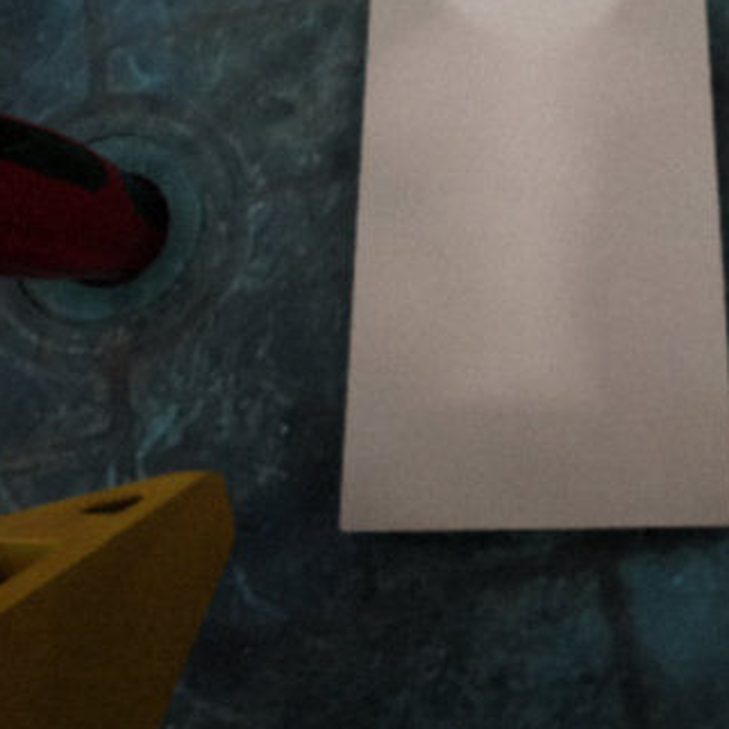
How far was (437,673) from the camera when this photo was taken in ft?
0.446

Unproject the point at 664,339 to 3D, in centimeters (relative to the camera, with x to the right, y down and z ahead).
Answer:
(5.6, -0.4, 10.6)

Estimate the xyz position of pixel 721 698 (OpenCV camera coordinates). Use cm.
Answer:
(6.8, 6.2, 11.8)

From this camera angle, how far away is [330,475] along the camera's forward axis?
5.64 inches

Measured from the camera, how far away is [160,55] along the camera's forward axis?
6.24 inches

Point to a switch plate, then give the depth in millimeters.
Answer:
(521,248), 115 millimeters

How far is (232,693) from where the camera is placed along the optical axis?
0.489ft

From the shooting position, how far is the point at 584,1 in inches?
4.34

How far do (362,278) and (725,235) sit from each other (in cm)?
7.7

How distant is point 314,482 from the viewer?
144 millimetres

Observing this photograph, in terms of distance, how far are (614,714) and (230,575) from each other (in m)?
0.079

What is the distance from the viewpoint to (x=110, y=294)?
16.0 cm

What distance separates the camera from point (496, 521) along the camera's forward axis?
117 mm
